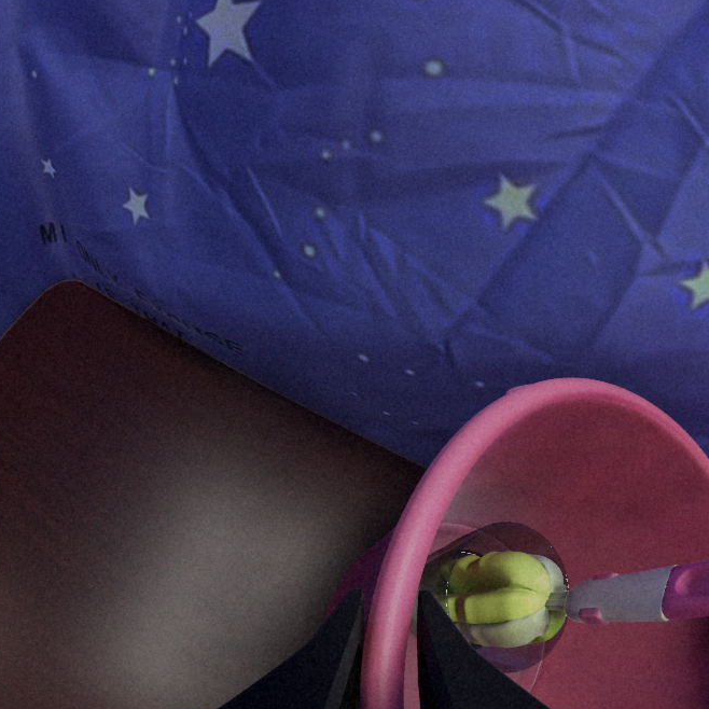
Depth comparison of point 679,603 and point 517,485: the farther is point 517,485.
Looking through the camera, point 101,605 is about 228 millimeters away.
The distance from the camera to point 661,633 comes out to 145 millimeters.
Point 463,471 and point 586,491 differ in depth, and the closer of them is point 463,471.
Point 59,290 sits 369 millimeters from the camera.
Point 463,471 lies at a distance from point 586,491 of about 135 millimeters.
